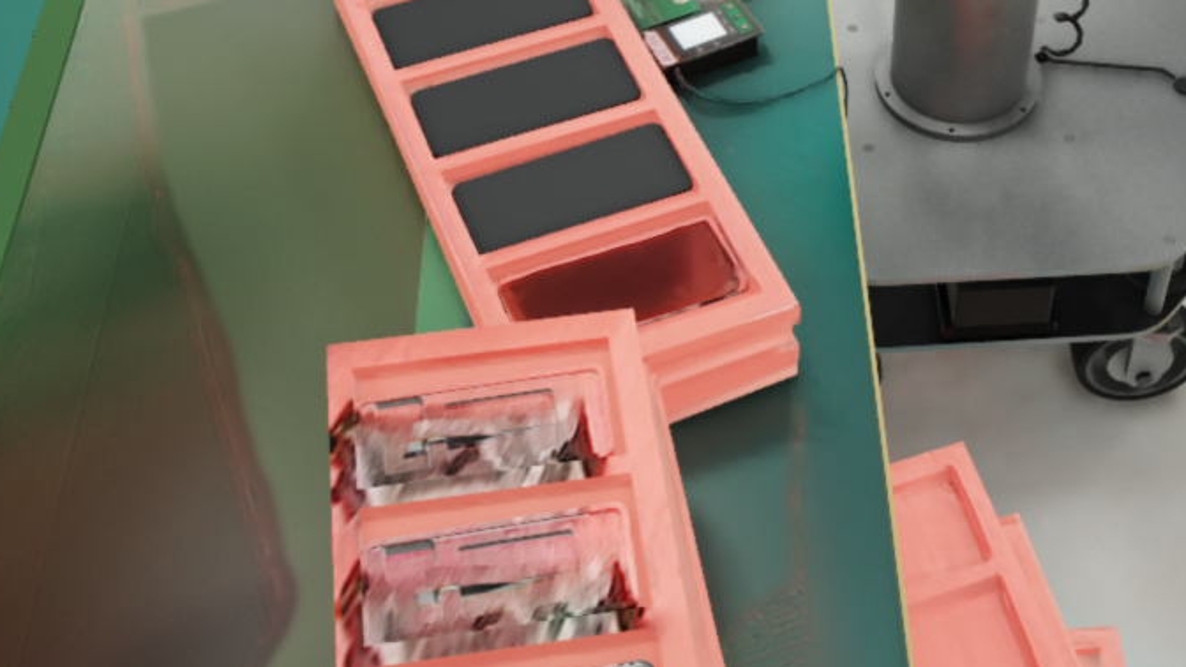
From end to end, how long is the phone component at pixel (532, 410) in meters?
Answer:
about 0.15 m
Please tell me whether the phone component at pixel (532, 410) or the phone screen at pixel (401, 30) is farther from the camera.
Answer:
the phone screen
